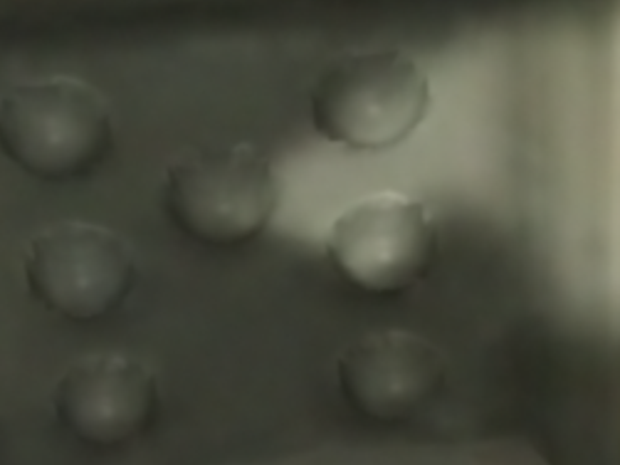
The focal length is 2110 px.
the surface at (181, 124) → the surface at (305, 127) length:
0.8 cm
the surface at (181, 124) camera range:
14.0 cm
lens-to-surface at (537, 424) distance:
15.6 cm
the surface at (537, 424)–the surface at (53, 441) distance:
3.6 cm
